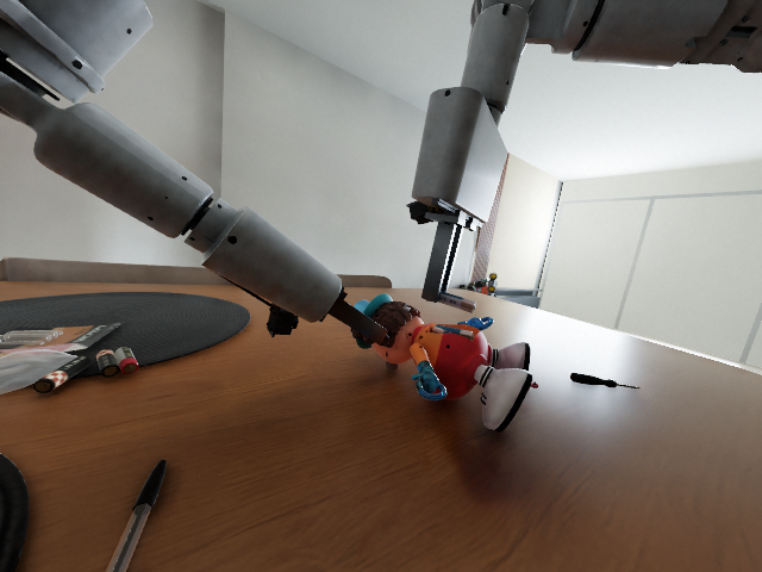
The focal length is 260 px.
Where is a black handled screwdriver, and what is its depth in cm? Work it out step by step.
Position in the image: (584, 377)
Edge pixels: (570, 376), (640, 388)
Size in pixels = sqrt((640 - 570)**2 + (388 - 376)**2) = 71 px
Real size ~ 11.1 cm
Depth = focal length * real size / size in pixels = 260 * 11.1 / 71 = 40.6 cm
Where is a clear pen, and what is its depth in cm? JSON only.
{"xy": [126, 546], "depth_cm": 13.4}
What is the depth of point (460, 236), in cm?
30.8
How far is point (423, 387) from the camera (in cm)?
25.5
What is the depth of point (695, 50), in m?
0.269
